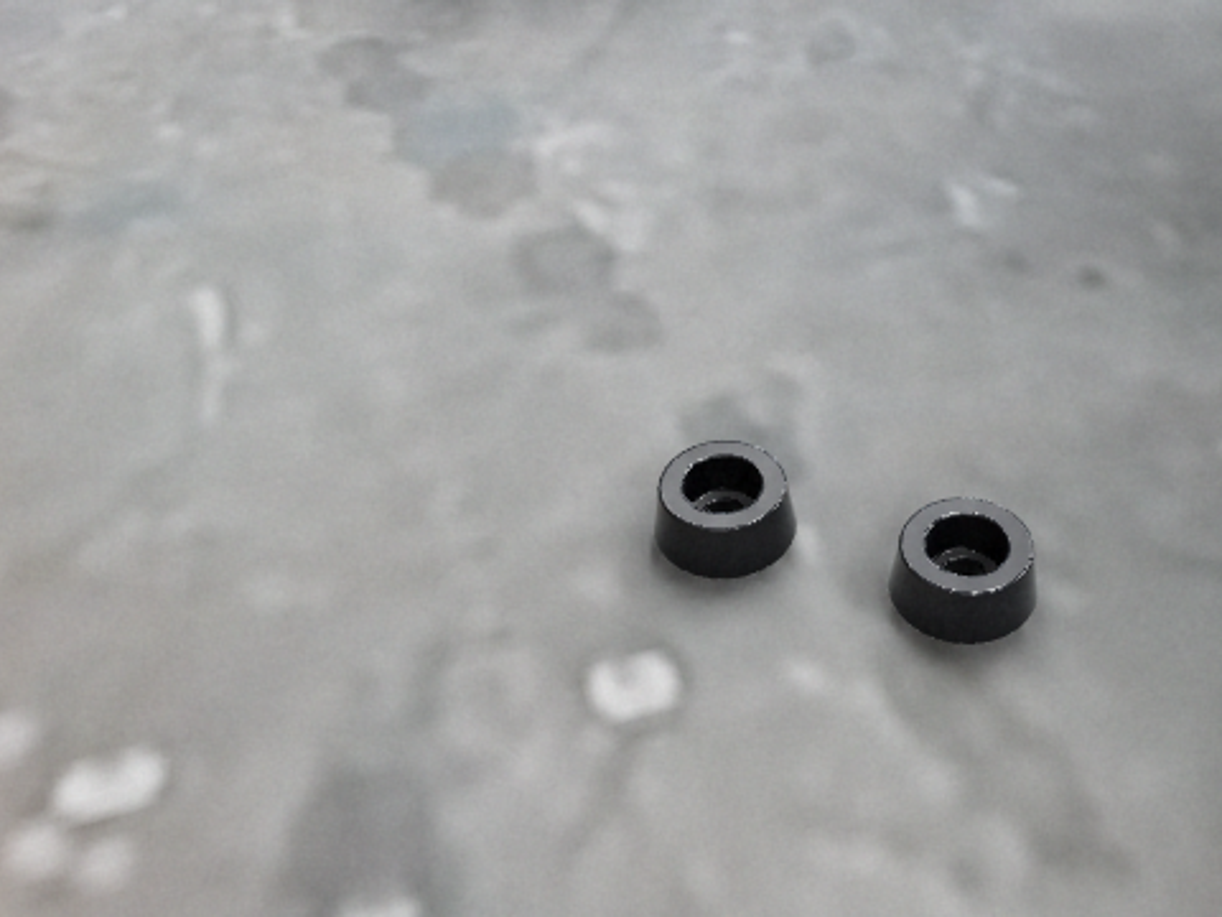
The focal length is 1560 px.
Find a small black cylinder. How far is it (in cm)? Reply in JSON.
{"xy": [754, 515], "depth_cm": 16.4}
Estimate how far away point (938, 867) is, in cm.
14.2
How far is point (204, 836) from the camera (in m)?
0.146
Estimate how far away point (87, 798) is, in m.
0.149
